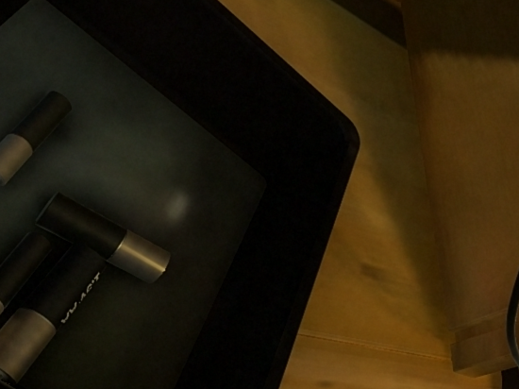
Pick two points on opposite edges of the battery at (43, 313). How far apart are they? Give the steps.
Physical span ≈ 1.4 cm
Edge pixels: (26, 299), (59, 327)
Span in the image = √((59 - 26)² + (327 - 299)²) = 43 px
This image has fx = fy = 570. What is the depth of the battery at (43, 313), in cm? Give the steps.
Distance from the camera = focal length · physical span / span in the image = 570 · 1.4 / 43 = 18.6 cm
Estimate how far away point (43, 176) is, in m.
0.21
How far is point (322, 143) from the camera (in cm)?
26.1
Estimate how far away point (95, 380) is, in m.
0.20
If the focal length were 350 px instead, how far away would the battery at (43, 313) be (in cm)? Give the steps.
Distance from the camera = focal length · physical span / span in the image = 350 · 1.4 / 43 = 11.4 cm
